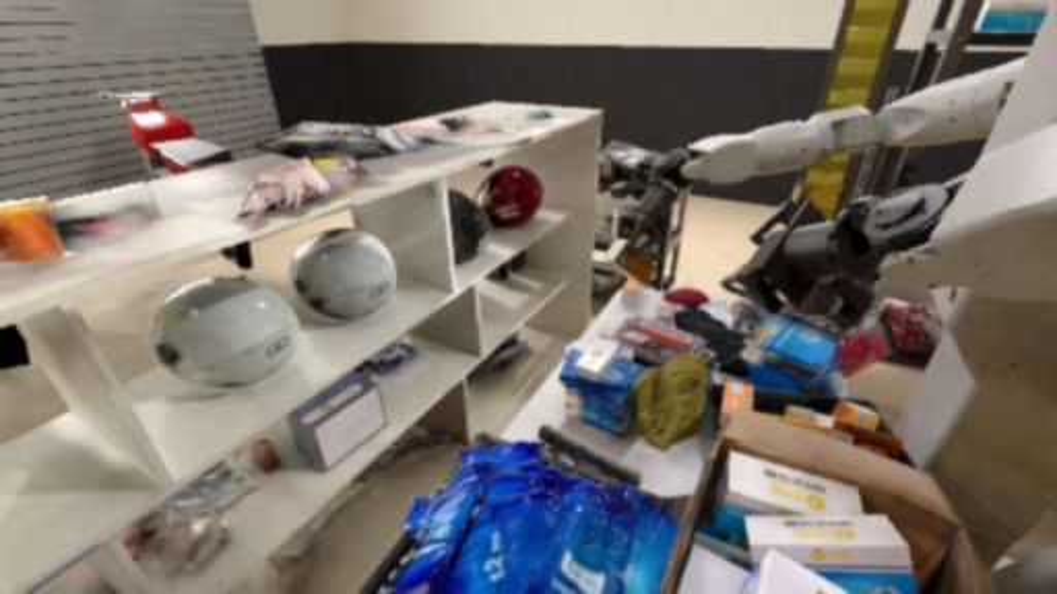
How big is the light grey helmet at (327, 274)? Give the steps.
True size: about 27.5 cm
Endpoints: (289, 274), (395, 274)
Size in pixels = 395 - 289 = 106 px
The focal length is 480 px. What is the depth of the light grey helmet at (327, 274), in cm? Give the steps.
Depth = focal length * true size / size in pixels = 480 * 27.5 / 106 = 124.5 cm
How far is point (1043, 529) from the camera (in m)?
1.542
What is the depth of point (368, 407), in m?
1.327
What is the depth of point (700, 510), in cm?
59.8
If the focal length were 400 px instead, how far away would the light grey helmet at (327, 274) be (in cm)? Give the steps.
Depth = focal length * true size / size in pixels = 400 * 27.5 / 106 = 103.8 cm
